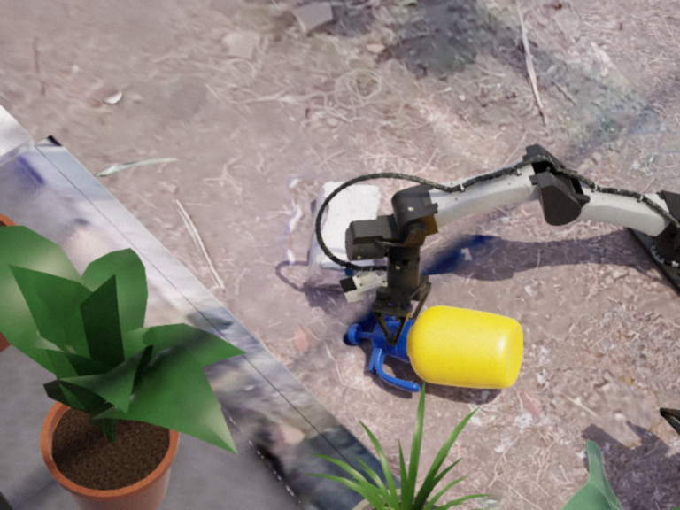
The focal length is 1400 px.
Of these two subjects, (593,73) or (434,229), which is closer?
(434,229)

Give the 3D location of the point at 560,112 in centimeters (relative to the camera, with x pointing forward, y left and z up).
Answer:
(281.9, -44.4, 28.7)

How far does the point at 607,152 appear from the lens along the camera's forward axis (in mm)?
2751

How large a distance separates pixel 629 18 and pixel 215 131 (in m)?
0.932

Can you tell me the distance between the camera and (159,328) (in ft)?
5.582

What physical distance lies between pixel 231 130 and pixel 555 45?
0.714m

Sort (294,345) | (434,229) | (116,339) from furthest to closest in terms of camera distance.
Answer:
(294,345) > (434,229) > (116,339)

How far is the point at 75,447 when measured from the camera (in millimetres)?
1800

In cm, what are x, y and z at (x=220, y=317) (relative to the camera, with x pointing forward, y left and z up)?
(206.0, 17.7, -9.2)

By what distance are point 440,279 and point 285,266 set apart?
29.1cm

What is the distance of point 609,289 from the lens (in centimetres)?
256.5

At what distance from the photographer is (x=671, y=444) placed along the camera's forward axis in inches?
94.59

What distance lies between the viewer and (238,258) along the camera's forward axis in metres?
2.632

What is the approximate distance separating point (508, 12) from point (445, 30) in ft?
0.480

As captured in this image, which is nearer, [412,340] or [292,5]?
[412,340]

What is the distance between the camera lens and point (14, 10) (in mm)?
3009

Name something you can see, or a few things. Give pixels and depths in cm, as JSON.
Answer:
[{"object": "yellow container", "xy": [449, 335], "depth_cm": 237.1}]

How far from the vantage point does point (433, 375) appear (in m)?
2.400
